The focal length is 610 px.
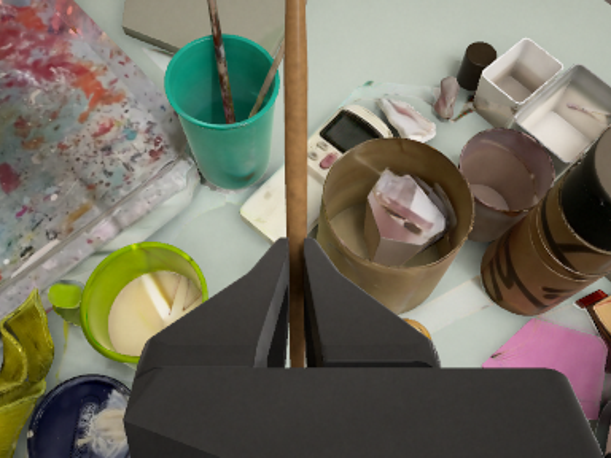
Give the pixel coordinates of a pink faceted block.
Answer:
(392, 229)

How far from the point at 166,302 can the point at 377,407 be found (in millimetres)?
397

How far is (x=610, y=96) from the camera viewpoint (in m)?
0.536

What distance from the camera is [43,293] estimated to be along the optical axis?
484 mm

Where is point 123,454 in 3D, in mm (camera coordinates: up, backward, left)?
(-169, -458, 137)

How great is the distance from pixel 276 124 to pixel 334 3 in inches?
6.48

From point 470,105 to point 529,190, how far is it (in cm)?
12.7

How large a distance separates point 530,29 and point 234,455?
25.67 inches

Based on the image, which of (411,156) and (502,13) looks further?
(502,13)

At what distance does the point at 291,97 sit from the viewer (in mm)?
159

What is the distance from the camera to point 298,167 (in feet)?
0.540

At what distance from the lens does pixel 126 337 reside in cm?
45.9

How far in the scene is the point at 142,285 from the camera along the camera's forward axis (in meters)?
0.476

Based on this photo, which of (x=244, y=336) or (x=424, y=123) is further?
(x=424, y=123)

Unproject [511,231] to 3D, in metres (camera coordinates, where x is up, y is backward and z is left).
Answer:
(-0.002, -0.477, -0.162)

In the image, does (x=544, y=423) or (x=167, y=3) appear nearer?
(x=544, y=423)

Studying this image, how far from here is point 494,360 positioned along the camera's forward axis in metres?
0.497

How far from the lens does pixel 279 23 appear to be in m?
0.621
